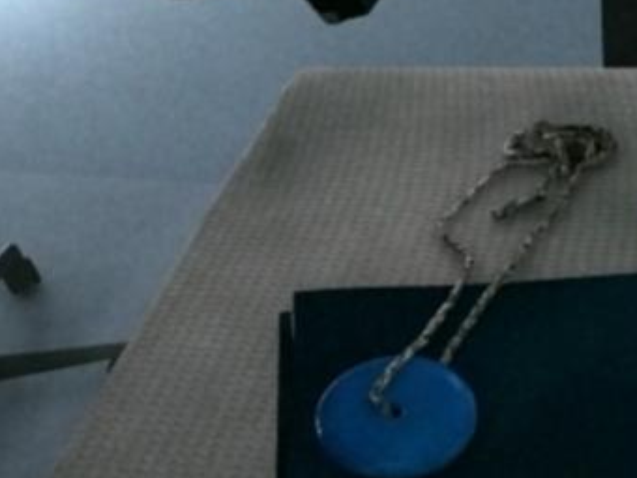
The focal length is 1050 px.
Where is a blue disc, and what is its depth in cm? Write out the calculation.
Pixel: (446, 420)
Endpoints: (315, 419), (475, 419)
Size in pixels = 475 − 315 = 160 px
Actual size ≈ 10.2 cm
Depth = focal length × actual size ÷ size in pixels = 1050 × 10.2 ÷ 160 = 66.9 cm
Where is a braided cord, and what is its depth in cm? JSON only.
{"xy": [576, 130], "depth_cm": 89.5}
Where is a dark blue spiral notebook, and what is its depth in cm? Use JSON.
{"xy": [551, 366], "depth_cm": 69.5}
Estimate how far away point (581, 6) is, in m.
2.629
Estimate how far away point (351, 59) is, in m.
2.602
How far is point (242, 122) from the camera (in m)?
2.452
